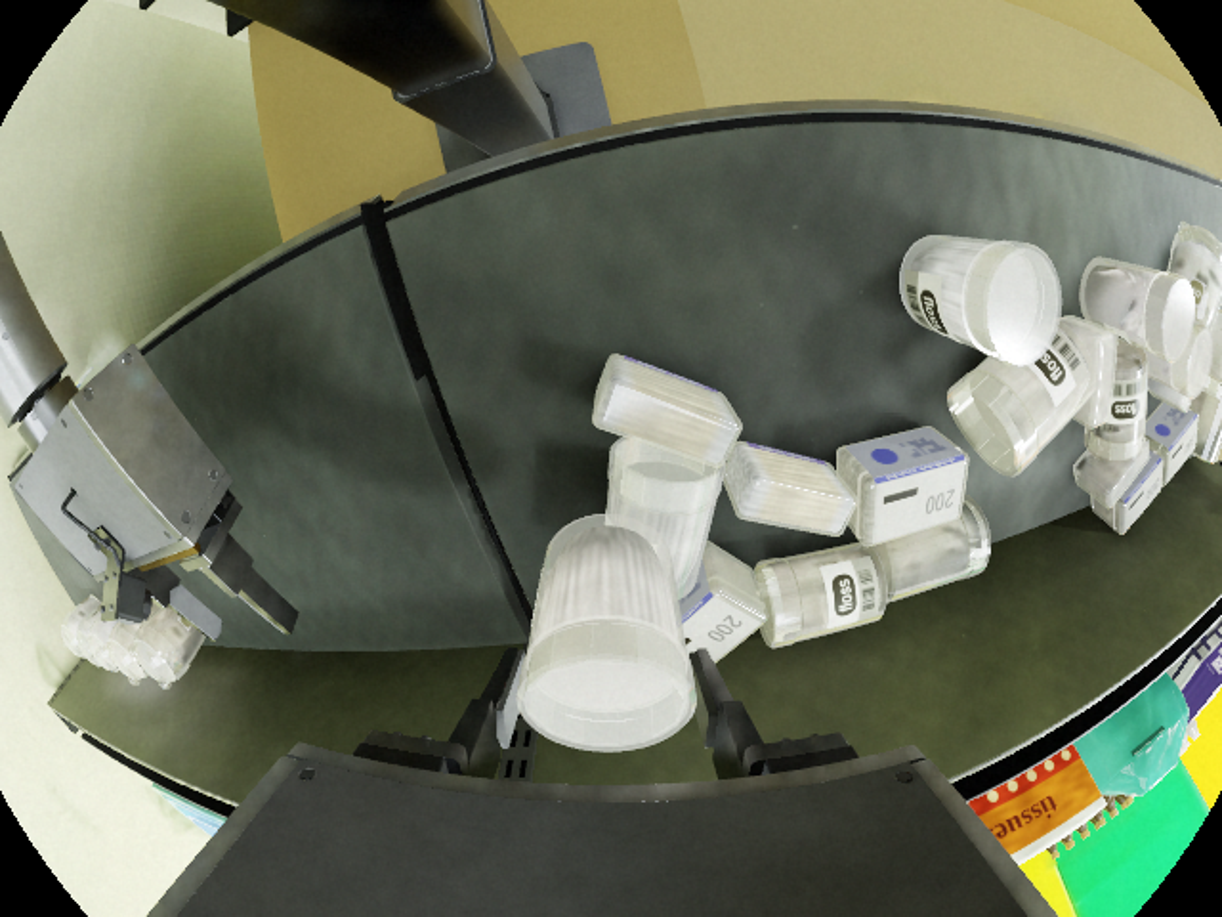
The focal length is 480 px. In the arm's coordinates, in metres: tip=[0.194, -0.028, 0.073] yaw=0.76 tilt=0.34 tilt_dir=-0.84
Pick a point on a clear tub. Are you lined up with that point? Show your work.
Clear tub: pixel (841, 591)
Spot straight below the gripper: (609, 573)
Error right in the image ≈ 0.149 m
Error up in the image ≈ -0.051 m
Image right, in the arm's axes = (cos(yaw), sin(yaw)) = (cos(0.76), sin(0.76)) = (0.725, 0.689)
Image up, in the arm's axes = (-sin(yaw), cos(yaw)) = (-0.689, 0.725)
Move = error right × image right + error up × image up = 0.149 × (0.725, 0.689) + (-0.051) × (-0.689, 0.725) = (0.143, 0.066) m
Goal = tip + move = (0.194, -0.028) + (0.143, 0.066) = (0.337, 0.038) m
Length of the move = √(0.143² + 0.066²) = 0.157 m
Lined up (within 0.02 m)? 0.157 ≥ 0.02, so no
